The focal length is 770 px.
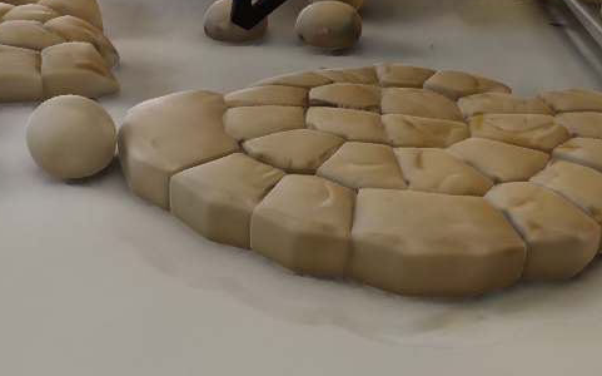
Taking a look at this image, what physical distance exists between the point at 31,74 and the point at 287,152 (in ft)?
0.69

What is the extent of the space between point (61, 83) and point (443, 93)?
0.840 ft

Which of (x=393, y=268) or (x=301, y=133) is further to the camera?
(x=301, y=133)

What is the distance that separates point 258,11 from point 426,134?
125mm

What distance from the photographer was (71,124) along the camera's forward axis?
1.362ft

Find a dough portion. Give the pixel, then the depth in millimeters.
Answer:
(389,243), 354 millimeters

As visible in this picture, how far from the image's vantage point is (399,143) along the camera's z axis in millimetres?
437

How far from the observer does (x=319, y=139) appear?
423 millimetres

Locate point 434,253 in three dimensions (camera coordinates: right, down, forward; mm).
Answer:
(60, 30, 352)

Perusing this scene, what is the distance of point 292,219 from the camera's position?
0.36 m

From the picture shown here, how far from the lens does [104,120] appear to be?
1.406ft

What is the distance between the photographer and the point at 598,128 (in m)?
0.47

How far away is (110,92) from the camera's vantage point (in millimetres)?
537

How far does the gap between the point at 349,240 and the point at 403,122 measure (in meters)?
0.12

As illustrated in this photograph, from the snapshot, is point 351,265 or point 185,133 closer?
point 351,265

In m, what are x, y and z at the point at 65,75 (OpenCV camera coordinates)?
(-0.159, -0.076, 0.519)

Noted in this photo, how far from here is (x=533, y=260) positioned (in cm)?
37.2

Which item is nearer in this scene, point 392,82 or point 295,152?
point 295,152
